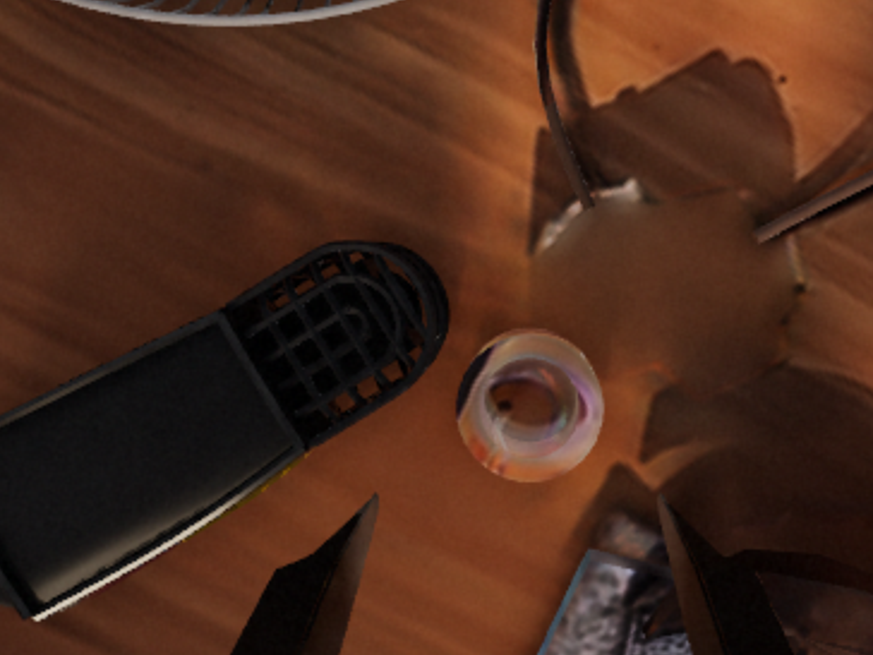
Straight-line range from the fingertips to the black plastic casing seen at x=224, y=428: 9.7 cm.
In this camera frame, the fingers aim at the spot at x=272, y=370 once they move up.
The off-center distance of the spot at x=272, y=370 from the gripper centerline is 7.8 cm left.
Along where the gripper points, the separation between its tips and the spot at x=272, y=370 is 4.1 cm.
